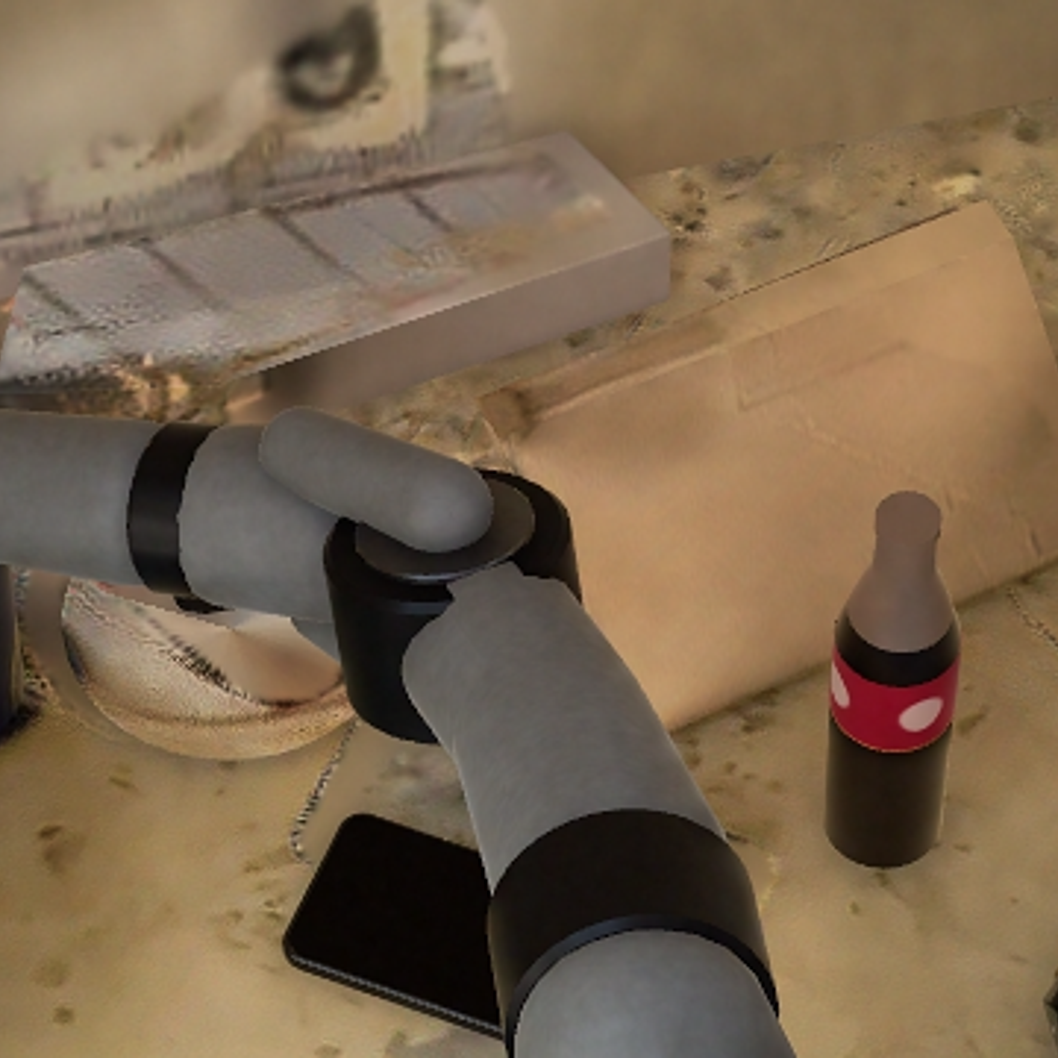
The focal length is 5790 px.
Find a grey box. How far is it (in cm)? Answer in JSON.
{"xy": [427, 280], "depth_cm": 252.6}
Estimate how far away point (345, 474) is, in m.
2.03
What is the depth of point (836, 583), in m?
2.44
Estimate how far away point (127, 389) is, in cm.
249.5
